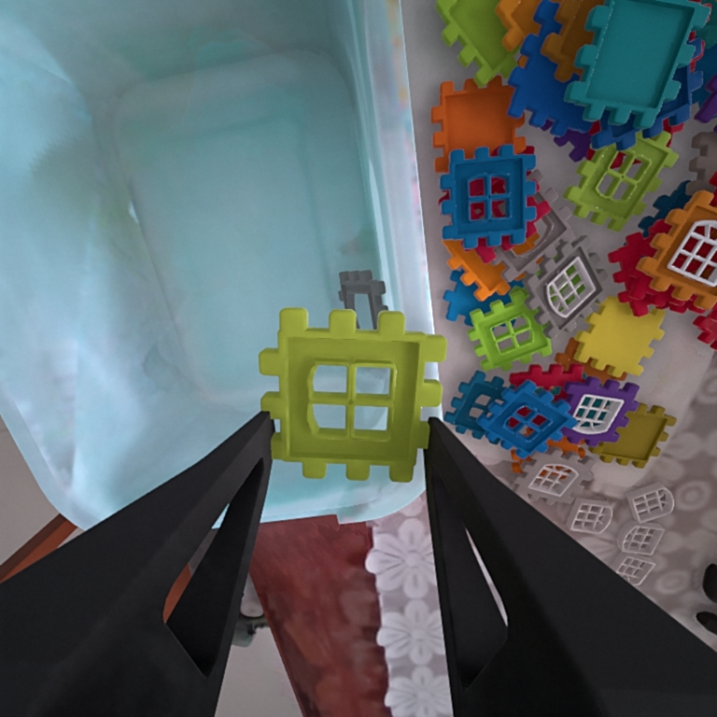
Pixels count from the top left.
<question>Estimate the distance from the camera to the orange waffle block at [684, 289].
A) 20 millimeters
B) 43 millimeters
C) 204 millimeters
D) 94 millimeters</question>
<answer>C</answer>
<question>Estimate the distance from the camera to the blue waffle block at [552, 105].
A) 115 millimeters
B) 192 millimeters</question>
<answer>B</answer>
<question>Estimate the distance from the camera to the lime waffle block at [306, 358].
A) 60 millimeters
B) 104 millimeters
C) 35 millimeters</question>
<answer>B</answer>
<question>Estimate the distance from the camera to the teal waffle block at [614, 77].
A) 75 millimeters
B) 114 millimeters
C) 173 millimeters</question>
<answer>C</answer>
